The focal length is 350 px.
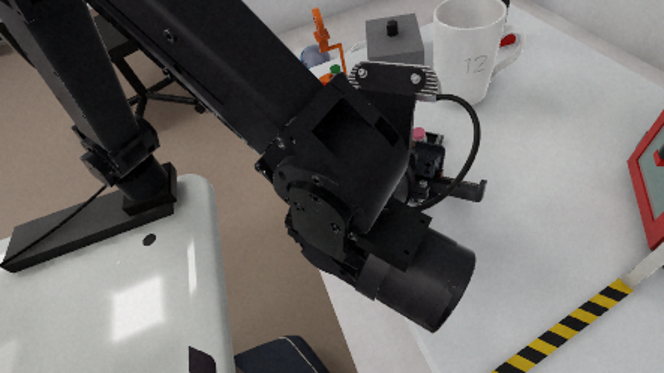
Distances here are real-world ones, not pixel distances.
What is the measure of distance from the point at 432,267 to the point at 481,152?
0.28 m

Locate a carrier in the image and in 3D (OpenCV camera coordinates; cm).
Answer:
[323,41], at (-1.1, -21.0, 49.5)

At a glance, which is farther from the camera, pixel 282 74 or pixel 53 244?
pixel 53 244

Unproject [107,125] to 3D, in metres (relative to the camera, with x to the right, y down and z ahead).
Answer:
(-0.225, -0.063, 0.359)

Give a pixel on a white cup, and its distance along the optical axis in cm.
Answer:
[463, 44], 40.1 cm

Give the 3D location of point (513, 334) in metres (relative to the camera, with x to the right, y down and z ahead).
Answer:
(0.161, 0.130, 0.307)

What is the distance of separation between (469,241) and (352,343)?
167 millimetres

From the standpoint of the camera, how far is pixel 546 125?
437mm

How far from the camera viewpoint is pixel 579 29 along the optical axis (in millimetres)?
629

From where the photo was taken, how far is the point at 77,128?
0.40m

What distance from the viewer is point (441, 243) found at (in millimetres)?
218

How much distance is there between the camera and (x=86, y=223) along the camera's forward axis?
51.4 cm

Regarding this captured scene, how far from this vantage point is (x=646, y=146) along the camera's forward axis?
336mm

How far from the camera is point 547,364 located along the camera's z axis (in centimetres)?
29.0

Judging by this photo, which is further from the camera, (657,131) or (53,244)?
(53,244)

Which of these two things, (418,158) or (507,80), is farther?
(507,80)

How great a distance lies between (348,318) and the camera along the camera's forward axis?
1.318 feet

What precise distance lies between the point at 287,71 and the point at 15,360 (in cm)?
50.7

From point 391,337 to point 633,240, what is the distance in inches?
10.19
